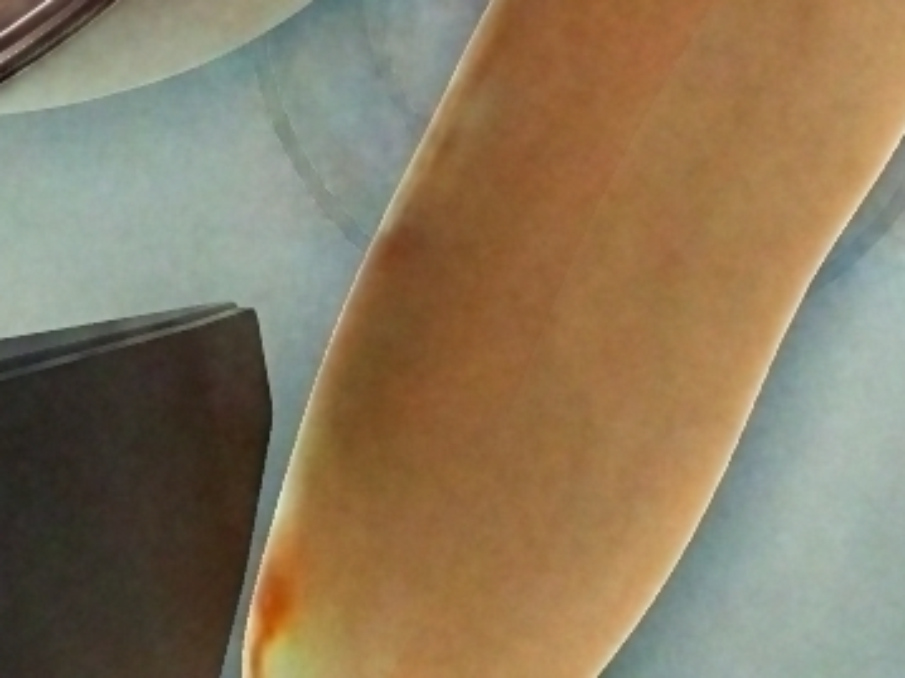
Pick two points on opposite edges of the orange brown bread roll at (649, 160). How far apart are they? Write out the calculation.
True size ≈ 3.1 cm
Edges: (459, 60), (826, 254)
Apparent size = √((826 − 459)² + (254 − 60)²) = 415 px
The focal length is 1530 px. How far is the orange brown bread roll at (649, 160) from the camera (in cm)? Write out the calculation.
Depth = focal length × true size / apparent size = 1530 × 3.1 / 415 = 11.4 cm
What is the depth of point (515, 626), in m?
0.107
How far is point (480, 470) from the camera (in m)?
0.107
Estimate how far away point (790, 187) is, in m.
0.108
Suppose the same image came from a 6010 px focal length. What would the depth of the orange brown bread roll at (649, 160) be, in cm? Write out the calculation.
Depth = focal length × true size / apparent size = 6010 × 3.1 / 415 = 44.9 cm
